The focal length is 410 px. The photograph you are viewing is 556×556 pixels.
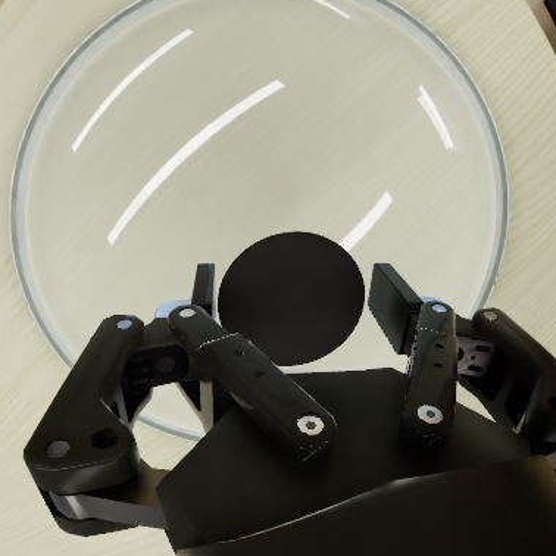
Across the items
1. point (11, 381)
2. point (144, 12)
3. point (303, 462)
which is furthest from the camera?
point (11, 381)

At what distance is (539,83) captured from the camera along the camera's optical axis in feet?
0.63

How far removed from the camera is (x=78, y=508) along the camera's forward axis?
0.218 ft

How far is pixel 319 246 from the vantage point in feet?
0.48

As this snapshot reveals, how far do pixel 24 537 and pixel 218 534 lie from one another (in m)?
0.44

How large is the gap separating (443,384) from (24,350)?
0.790 feet

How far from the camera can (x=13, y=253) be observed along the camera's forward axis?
0.582ft

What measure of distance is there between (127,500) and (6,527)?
0.42 metres

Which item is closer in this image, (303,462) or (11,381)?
(303,462)

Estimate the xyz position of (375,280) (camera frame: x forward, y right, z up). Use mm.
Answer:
(163, 40, -1)

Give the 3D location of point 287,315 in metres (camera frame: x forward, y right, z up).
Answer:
(0.154, 0.004, -0.014)

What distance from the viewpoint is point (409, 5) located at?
0.553 feet

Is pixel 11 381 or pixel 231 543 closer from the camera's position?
pixel 231 543

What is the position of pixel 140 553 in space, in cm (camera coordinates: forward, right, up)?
(33.6, -13.3, -28.9)

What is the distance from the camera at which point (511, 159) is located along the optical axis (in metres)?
0.21

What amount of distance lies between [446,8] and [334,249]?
151 millimetres

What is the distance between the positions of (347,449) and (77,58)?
0.18 meters

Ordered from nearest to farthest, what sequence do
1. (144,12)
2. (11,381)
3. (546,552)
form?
(546,552), (144,12), (11,381)

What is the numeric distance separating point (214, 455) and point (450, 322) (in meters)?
0.08

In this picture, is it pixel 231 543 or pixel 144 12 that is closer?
pixel 231 543

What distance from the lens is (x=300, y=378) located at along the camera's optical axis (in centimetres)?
9.7

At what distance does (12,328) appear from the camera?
0.695 feet

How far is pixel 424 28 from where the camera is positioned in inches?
6.38
